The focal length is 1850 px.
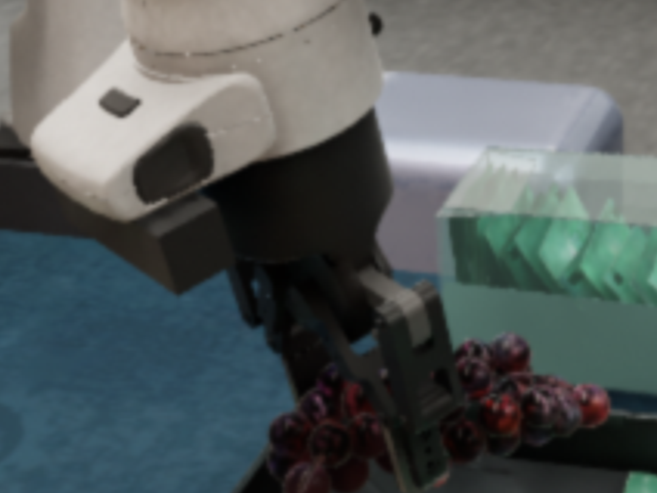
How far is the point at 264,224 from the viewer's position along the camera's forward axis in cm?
69.7

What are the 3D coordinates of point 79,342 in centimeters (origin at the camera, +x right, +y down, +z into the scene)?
(-13.7, 5.3, 104.3)

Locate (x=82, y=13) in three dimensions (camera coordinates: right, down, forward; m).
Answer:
(-0.167, -0.158, 1.269)

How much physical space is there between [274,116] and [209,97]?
0.026 m

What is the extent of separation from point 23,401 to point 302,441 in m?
0.252

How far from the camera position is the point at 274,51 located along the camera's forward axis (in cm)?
65.3

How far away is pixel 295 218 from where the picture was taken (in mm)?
694

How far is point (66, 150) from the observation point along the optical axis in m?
0.670

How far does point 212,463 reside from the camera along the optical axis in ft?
2.992

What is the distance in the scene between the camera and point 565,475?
2.844ft

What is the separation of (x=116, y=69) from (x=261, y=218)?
7.7 centimetres

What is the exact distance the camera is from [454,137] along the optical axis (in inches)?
50.02

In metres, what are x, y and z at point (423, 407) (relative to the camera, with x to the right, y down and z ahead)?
(0.037, 0.062, 0.716)

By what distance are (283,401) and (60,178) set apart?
1.056 ft

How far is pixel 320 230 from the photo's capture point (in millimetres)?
698

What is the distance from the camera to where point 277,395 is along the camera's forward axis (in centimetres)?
97.4
